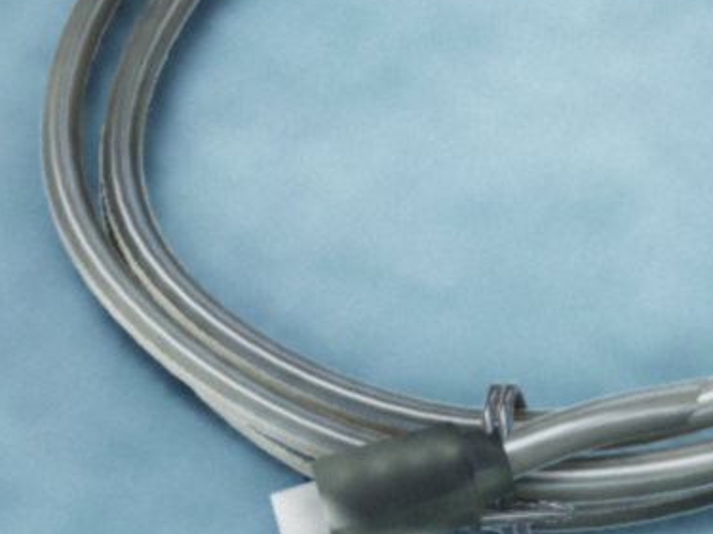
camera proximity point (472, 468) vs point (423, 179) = point (472, 468)
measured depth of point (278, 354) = 11.7 inches
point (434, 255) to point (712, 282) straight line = 1.2 inches
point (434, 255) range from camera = 12.4 inches
